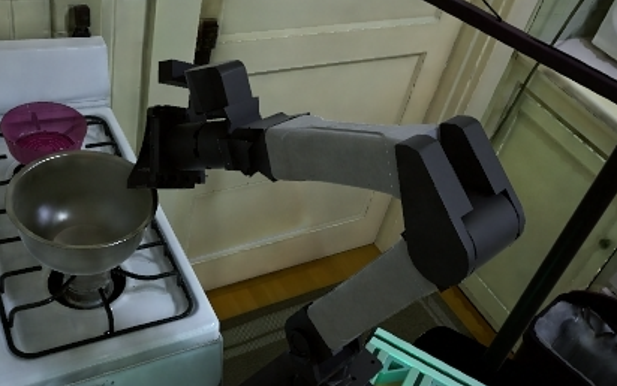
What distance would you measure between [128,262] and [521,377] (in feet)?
2.11

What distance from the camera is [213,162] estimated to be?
0.79 meters

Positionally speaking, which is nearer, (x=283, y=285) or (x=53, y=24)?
(x=53, y=24)

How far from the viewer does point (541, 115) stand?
1867 mm

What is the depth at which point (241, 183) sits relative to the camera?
73.21 inches

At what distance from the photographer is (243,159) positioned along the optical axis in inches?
28.28

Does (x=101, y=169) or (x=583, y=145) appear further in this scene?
(x=583, y=145)

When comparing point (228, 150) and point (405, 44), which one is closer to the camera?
point (228, 150)

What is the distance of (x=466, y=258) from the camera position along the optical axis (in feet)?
1.76

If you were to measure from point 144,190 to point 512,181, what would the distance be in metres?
1.38

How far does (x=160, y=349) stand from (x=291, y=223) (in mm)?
1260

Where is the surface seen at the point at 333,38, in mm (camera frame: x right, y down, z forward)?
(61, -379, 1667)

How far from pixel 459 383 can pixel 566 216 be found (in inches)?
39.16

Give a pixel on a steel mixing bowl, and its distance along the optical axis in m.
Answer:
(84, 232), 0.919 m

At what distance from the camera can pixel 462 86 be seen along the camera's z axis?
1902mm

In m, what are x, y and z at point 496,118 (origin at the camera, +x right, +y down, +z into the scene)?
(0.562, -0.222, 2.025)

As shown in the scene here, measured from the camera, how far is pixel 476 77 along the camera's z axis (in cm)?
185.7

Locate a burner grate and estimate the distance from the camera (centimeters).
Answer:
(12,311), 82.6 centimeters

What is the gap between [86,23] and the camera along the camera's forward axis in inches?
45.52
